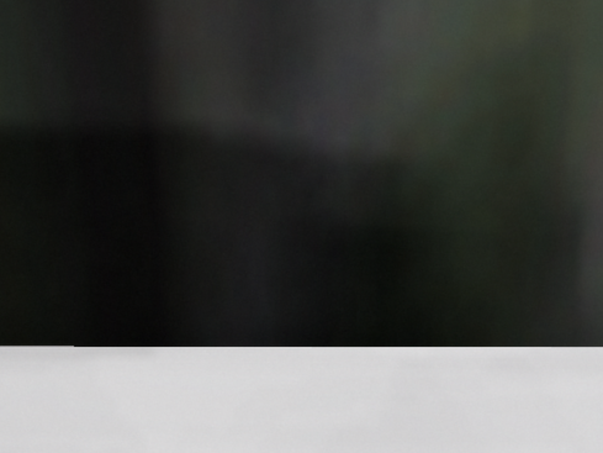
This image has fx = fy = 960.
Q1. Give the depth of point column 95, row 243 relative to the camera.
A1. 128 millimeters

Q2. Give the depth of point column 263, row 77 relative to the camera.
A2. 115 millimeters

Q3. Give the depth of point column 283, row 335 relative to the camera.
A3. 125 millimeters

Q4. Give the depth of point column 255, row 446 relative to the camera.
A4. 66 millimeters

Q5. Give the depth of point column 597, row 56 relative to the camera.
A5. 114 millimeters

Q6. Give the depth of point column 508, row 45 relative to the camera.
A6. 113 millimeters

